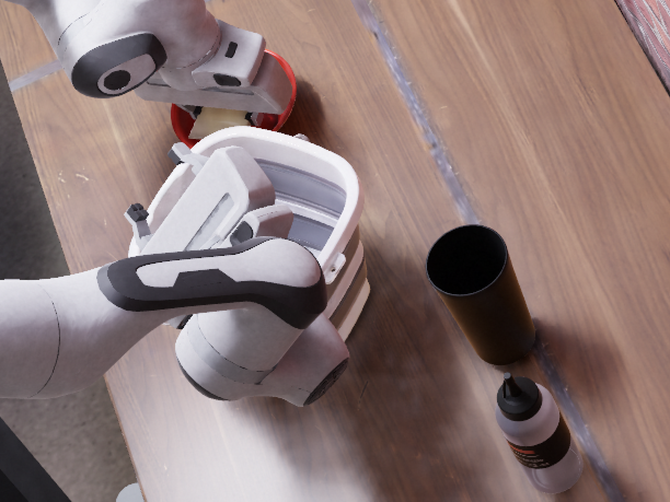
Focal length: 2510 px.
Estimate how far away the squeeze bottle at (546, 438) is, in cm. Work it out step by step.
Real span ≈ 6.2 cm
Edge pixels: (514, 454), (567, 428)
Apparent span = √((567 - 514)² + (454 - 428)²) = 59 px
Depth = focal length · real span / apparent span = 2510 · 6.2 / 59 = 263.8 cm
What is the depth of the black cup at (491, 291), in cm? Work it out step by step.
Real span ≈ 8.2 cm
Edge pixels: (447, 307), (518, 283)
Apparent span = √((518 - 447)² + (307 - 283)²) = 75 px
Depth = focal length · real span / apparent span = 2510 · 8.2 / 75 = 274.4 cm
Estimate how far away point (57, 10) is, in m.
2.867
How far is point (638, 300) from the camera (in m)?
2.765
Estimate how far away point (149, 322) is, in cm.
233.5
